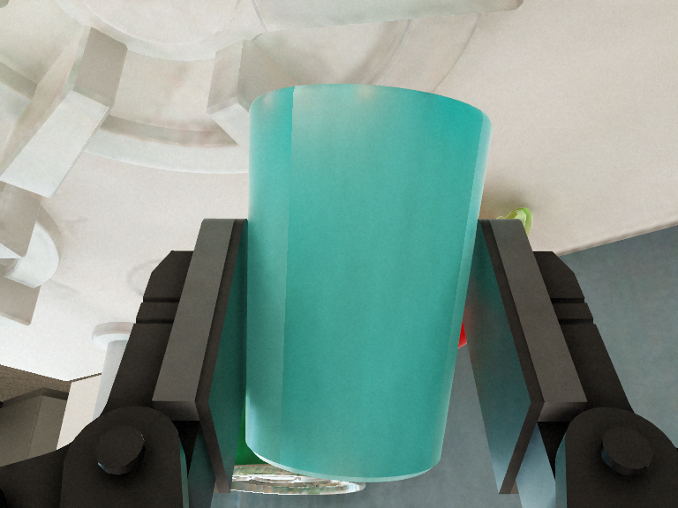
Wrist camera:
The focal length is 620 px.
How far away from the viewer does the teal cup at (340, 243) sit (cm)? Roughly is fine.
about 9 centimeters
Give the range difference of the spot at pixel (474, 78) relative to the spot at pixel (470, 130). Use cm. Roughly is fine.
about 6 centimeters
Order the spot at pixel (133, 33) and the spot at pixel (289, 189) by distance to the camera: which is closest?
the spot at pixel (289, 189)
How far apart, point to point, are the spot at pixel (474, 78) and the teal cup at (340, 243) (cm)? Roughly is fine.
about 8 centimeters
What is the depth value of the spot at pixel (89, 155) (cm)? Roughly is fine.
about 18 centimeters
